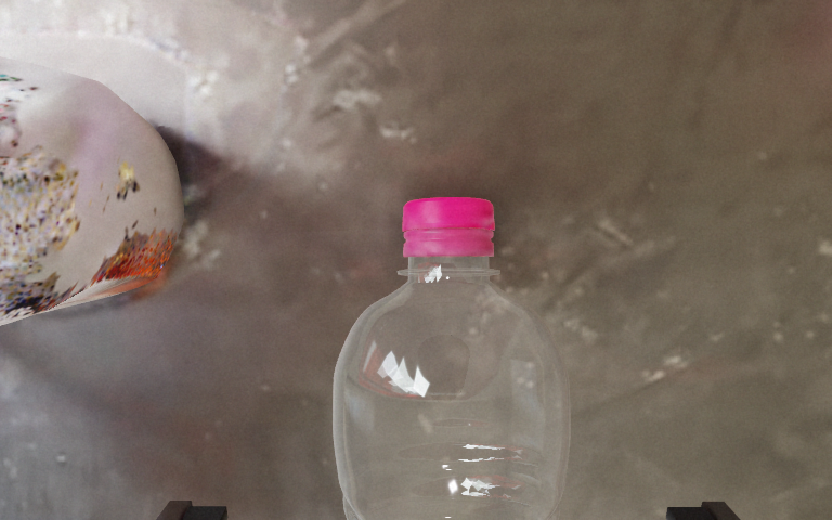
how much sideways and how much vertical for the gripper to target the spot at pixel (557, 313) Right 4.7cm, then up 1.6cm
Along the line the hand is pointing, how far ahead of the fingertips does the spot at pixel (308, 324) lie? 7.2cm
Horizontal alignment with the spot at pixel (323, 410) requires moving which way, left or right? Left
If the hand keeps moving straight where it points, how far until the fingertips are level with the spot at pixel (557, 313)? 7.2cm
Please report the up or down distance, in the wrist camera image, between the gripper's pointing line and the spot at pixel (308, 324). Up 1.1cm
Need the left-right offset of the spot at pixel (308, 324) wrt the fingertips. Left 4.7cm
How far must I push the gripper forward so the fingertips line up with the spot at pixel (323, 410)? 6.5cm
